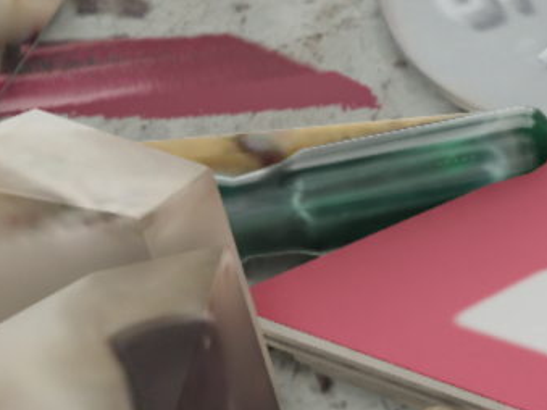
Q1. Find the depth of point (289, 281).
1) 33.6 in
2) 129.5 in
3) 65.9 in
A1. 1

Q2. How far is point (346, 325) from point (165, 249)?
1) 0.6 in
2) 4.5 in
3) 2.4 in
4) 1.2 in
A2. 3

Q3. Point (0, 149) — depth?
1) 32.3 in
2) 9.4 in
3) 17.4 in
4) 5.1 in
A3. 1

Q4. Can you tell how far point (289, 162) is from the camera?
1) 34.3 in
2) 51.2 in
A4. 1

